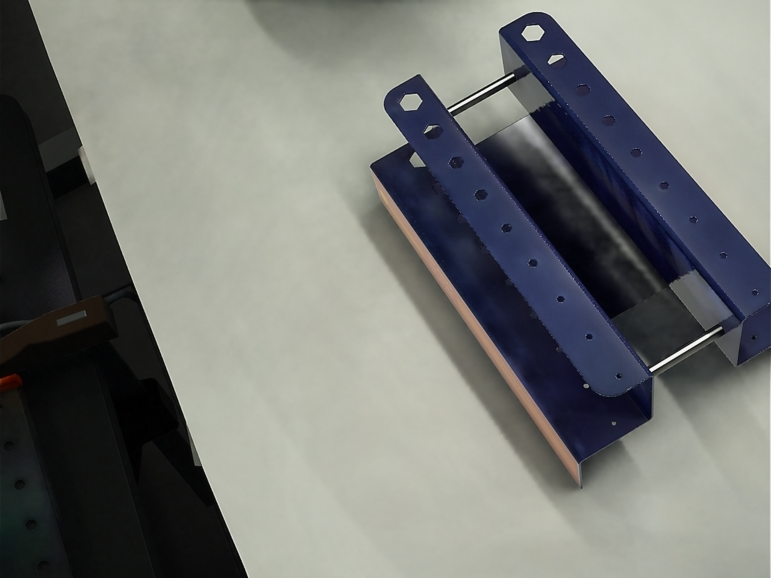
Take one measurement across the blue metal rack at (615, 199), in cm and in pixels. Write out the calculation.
True size ≈ 12.5 cm
Edges: (456, 309), (675, 157)
Size in the image = √((675 - 456)² + (309 - 157)²) = 267 px
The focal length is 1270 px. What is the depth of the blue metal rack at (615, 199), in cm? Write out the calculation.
Depth = focal length × true size / size in the image = 1270 × 12.5 / 267 = 59.5 cm
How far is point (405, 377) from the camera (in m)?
0.621
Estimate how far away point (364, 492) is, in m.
0.581
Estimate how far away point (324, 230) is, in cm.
67.0
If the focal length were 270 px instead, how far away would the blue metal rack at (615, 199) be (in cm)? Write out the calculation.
Depth = focal length × true size / size in the image = 270 × 12.5 / 267 = 12.6 cm
